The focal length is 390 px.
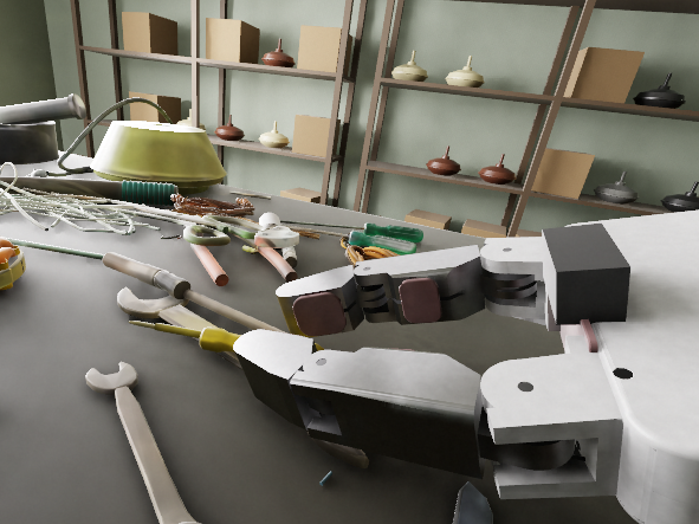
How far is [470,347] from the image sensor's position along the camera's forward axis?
31.6cm

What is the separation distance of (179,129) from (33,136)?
0.981 feet

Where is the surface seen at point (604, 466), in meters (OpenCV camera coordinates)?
(0.080, 0.065, 0.128)

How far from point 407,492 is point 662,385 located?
4.40 inches

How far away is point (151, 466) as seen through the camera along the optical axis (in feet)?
0.526

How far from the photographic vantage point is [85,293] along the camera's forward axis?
29.3cm

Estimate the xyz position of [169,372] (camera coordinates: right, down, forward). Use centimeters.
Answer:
(-11.1, 6.8, 22.6)

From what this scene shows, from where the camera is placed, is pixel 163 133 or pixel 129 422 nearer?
pixel 129 422

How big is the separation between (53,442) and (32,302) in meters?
0.153

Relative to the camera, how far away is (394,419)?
14.8cm

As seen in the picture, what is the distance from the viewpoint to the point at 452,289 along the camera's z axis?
228 mm

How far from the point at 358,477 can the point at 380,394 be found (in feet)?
0.209

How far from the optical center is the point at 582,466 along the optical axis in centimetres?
13.7

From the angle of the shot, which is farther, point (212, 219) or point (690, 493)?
point (212, 219)

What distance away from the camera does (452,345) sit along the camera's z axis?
313 mm

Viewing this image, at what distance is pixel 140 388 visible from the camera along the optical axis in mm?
209

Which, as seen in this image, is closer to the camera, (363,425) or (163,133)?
(363,425)
